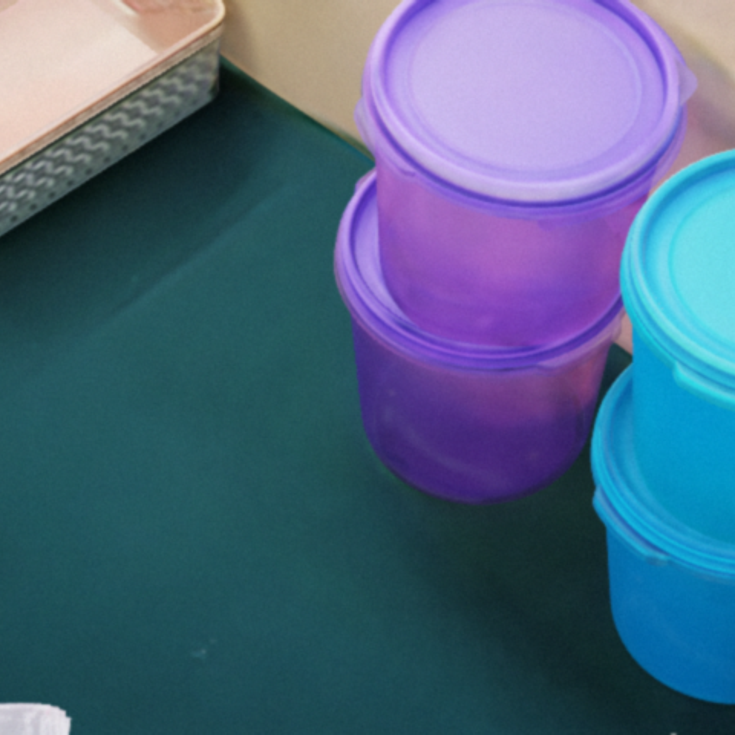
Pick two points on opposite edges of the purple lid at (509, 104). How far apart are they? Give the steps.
Physical span ~ 20.6 cm
Edge pixels: (367, 104), (682, 104)
Apparent span = 682 - 367 = 315 px
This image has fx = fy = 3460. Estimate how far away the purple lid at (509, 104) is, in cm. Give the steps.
Depth = focal length * physical span / apparent span = 3460 * 20.6 / 315 = 226.3 cm
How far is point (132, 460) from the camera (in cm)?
254.0
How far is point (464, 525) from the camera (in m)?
2.508
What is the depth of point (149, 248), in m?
2.677
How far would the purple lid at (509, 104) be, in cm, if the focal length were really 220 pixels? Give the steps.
Depth = focal length * physical span / apparent span = 220 * 20.6 / 315 = 14.4 cm
